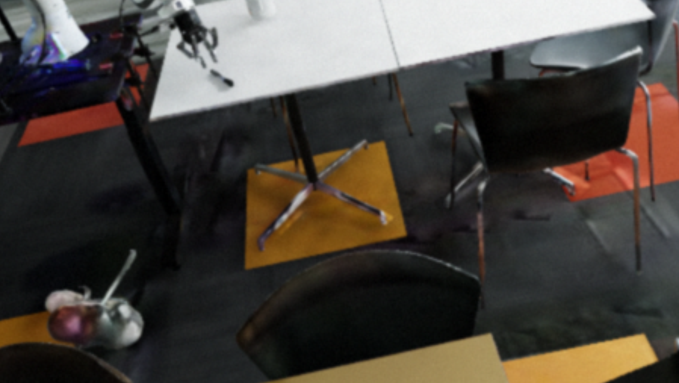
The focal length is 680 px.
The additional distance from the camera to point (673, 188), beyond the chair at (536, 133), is 2 ft.
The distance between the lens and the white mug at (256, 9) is 8 ft.
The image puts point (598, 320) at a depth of 7 ft.
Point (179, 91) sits 7 ft from the camera.
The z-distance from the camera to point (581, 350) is 7 ft.
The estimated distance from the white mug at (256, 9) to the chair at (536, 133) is 4 ft.
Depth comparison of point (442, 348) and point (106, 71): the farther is point (106, 71).
